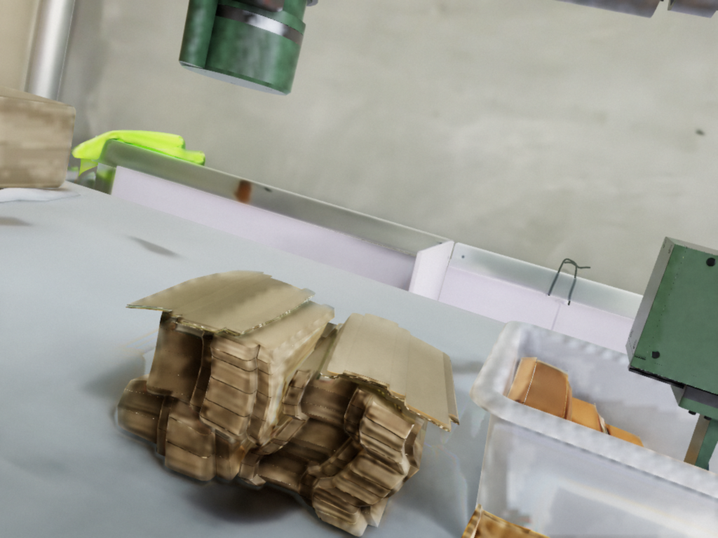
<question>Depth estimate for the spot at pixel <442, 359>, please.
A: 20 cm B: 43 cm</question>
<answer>B</answer>
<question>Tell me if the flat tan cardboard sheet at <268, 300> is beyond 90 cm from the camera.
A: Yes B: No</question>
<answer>B</answer>
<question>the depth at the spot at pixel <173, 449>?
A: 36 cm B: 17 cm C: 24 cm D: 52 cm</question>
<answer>A</answer>
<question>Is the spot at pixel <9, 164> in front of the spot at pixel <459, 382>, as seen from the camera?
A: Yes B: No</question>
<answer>B</answer>
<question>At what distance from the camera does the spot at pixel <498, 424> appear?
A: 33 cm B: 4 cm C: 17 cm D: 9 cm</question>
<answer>A</answer>
